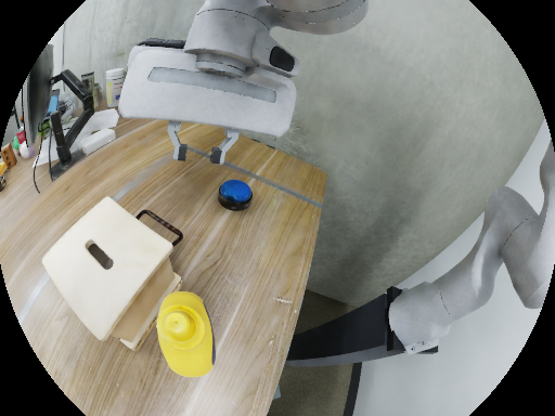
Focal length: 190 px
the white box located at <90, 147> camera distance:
44.2 cm.
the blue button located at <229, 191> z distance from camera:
43.5 cm.
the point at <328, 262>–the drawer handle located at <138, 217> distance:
100.5 cm.
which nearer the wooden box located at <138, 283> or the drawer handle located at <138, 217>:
The wooden box.
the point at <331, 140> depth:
66.4 cm.
